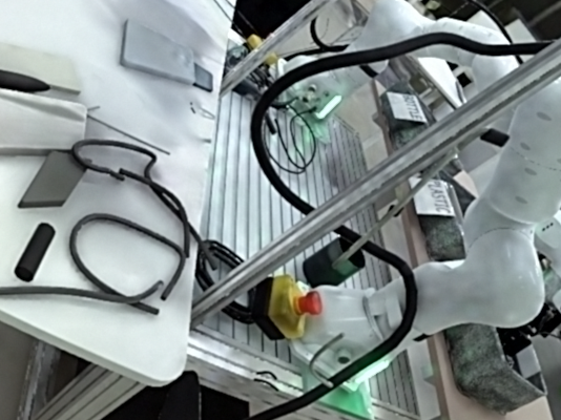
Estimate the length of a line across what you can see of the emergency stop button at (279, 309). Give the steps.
Real size ≈ 9.3 cm
Endpoints: (261, 330), (299, 287)
Apparent size = √((299 − 261)² + (330 − 287)²) = 57 px
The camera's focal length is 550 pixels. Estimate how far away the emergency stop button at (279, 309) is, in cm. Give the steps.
Distance from the camera = focal length × real size / apparent size = 550 × 9.3 / 57 = 89.7 cm
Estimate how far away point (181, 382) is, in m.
0.695
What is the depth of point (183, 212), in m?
0.681
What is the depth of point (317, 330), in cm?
87.7
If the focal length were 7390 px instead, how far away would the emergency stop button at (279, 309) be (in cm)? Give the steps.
Distance from the camera = focal length × real size / apparent size = 7390 × 9.3 / 57 = 1205.7 cm
